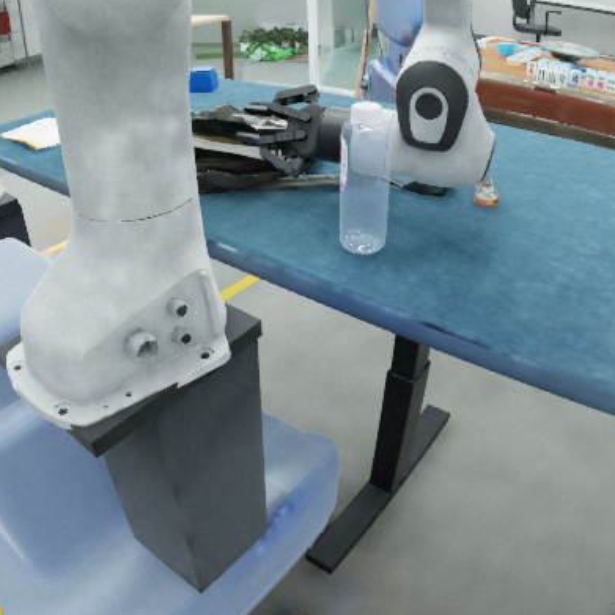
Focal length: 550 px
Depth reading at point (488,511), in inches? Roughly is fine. Roughly 48 inches
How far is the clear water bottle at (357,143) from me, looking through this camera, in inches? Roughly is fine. Roughly 23 inches
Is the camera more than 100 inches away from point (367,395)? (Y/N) N
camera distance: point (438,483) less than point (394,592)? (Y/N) N
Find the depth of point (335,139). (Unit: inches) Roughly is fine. Roughly 27 inches
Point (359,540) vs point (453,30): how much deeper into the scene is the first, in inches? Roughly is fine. Roughly 22 inches
